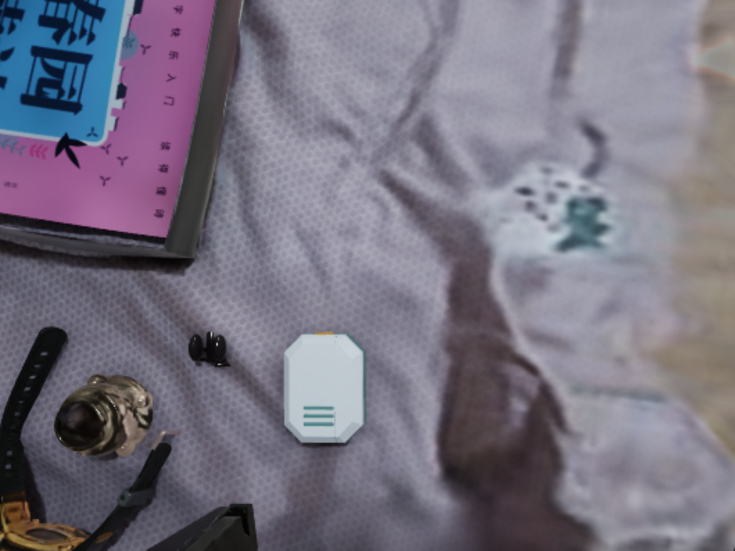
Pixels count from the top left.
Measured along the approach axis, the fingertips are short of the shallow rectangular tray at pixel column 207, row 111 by 27 centimeters.
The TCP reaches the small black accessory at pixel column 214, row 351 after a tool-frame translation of 15 centimeters left, 9 centimeters down and 22 centimeters forward.
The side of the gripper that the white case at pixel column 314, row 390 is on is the left.
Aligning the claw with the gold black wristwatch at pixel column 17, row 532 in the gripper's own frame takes 26 centimeters left and 18 centimeters down.
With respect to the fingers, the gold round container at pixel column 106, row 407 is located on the left.
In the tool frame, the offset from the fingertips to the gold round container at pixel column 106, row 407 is 21 centimeters left, 12 centimeters down and 20 centimeters forward.
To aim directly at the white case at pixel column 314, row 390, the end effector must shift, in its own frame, down.
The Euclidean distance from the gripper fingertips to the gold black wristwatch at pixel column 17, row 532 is 36 centimeters.
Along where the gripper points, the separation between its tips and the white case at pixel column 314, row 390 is 21 centimeters.
